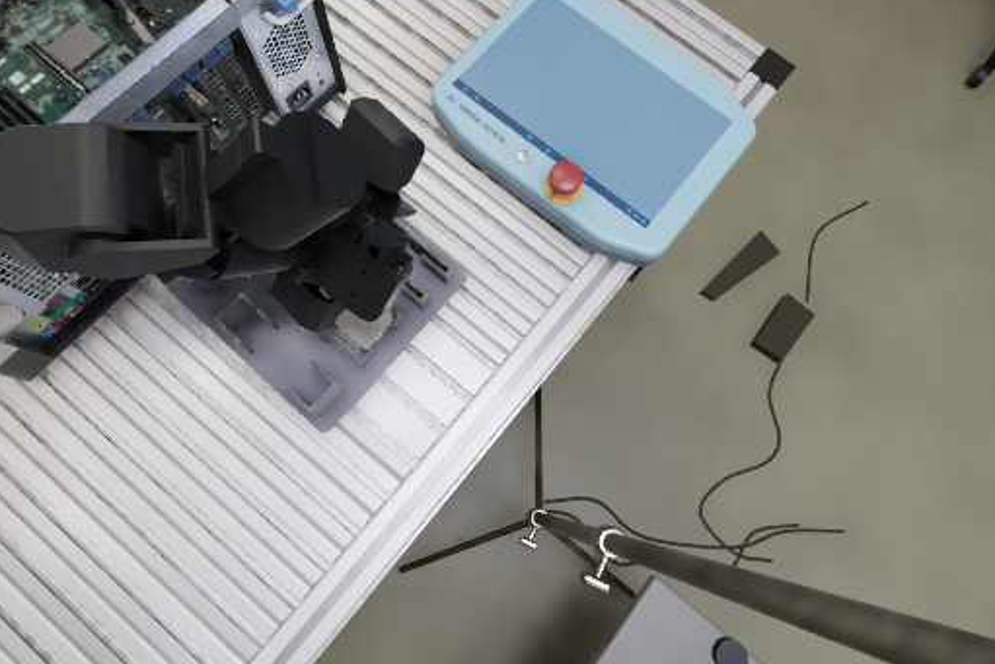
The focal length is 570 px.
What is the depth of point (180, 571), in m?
0.511
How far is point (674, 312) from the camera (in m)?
1.289
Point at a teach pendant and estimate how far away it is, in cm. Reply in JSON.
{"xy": [583, 158], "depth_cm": 58.0}
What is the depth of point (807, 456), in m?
1.228
